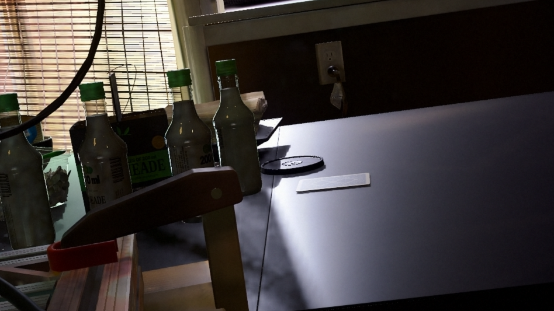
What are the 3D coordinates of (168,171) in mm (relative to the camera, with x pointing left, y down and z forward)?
(127, 19, 833)

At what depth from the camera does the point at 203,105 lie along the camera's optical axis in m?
1.21

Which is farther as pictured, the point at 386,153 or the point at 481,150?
the point at 386,153

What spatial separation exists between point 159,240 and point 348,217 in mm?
192

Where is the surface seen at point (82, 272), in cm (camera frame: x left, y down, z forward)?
(10.1, 6.1, 36.8)

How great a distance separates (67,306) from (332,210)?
45.5cm

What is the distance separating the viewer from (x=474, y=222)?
643mm

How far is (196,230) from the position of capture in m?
0.74

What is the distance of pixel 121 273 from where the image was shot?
35.8 centimetres

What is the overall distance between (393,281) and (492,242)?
109 millimetres

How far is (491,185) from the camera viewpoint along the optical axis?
2.502 ft

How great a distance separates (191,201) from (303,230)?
0.33 meters

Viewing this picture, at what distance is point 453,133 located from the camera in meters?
1.10

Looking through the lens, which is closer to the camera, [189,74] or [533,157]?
[189,74]

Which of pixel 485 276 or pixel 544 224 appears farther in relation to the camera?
pixel 544 224

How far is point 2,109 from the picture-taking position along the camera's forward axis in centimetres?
72.0

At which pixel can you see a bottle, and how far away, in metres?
(233, 151), 0.848 metres

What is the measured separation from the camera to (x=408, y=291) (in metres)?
0.51
